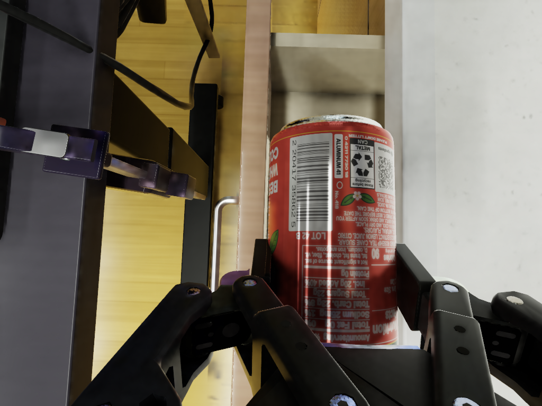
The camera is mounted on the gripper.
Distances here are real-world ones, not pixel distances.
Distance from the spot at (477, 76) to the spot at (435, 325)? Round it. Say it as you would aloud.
seven inches
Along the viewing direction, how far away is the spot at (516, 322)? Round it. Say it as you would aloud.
four inches
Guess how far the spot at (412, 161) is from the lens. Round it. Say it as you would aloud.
nine inches
